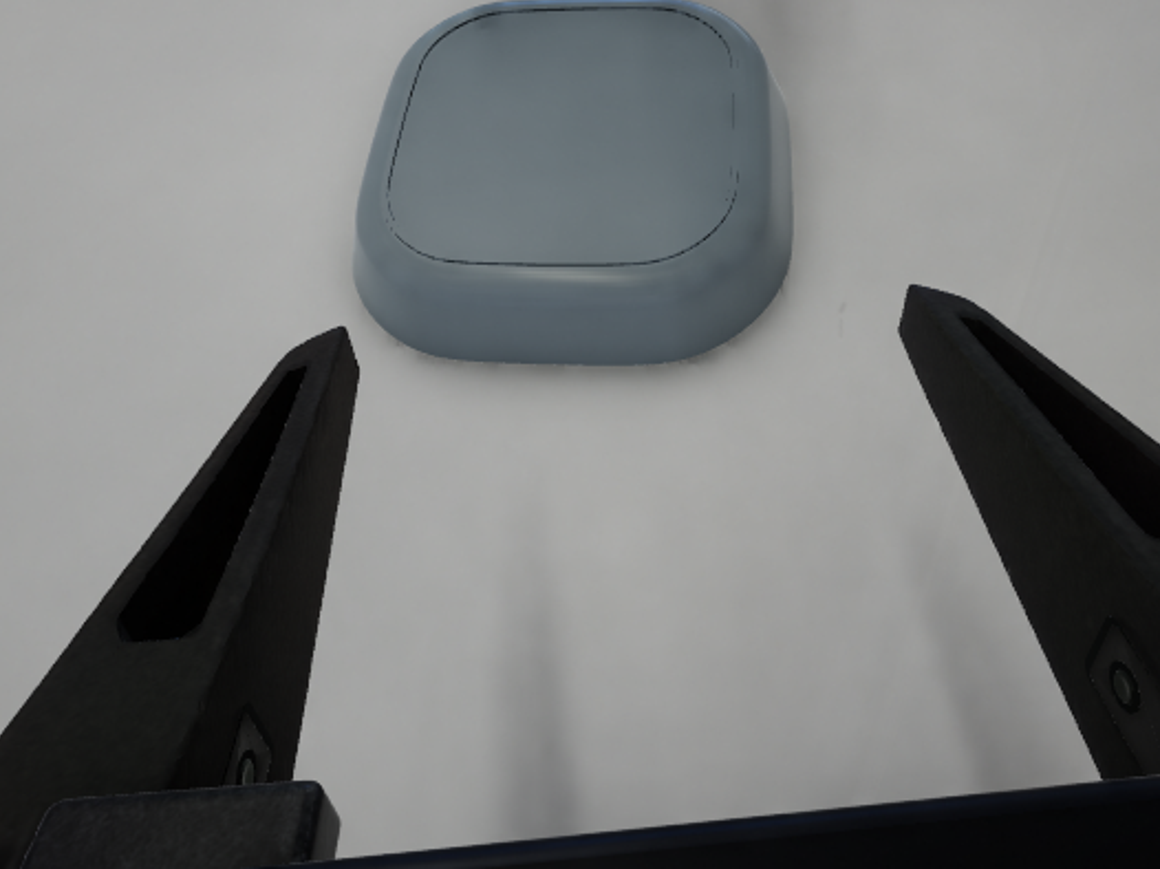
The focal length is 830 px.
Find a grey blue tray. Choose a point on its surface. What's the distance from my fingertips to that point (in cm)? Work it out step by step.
Where the fingertips would meet: pixel (633, 341), depth ≈ 12.4 cm
Grey blue tray: pixel (525, 208), depth ≈ 22.3 cm
Forward = object depth - fingertip depth = 22.3 - 12.4 = 9.9 cm
Right of the fingertips ≈ -2.7 cm
Down from the fingertips ≈ -3.6 cm
Total distance = √(forward² + right² + down²) = √(9.9² + (-2.7)² + (-3.6)²) = 10.9 cm
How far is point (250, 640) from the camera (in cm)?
7.8
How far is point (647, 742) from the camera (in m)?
0.179
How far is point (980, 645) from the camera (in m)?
0.183
